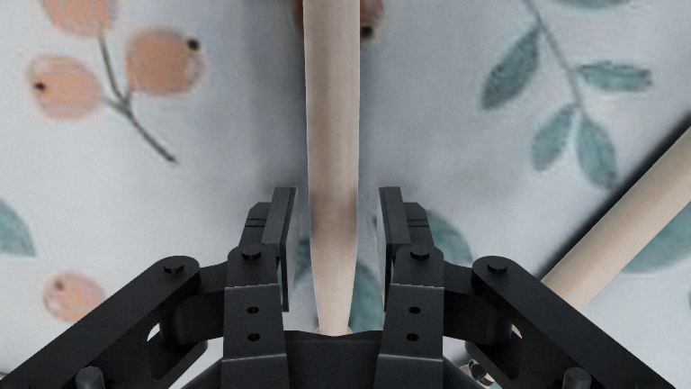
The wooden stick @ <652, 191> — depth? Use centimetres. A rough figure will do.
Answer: about 21 cm
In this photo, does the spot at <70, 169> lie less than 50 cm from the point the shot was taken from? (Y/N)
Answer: Y
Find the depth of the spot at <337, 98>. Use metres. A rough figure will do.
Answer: about 0.19 m
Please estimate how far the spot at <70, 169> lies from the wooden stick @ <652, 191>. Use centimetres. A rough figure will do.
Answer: about 18 cm
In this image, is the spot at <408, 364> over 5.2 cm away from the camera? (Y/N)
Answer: Y
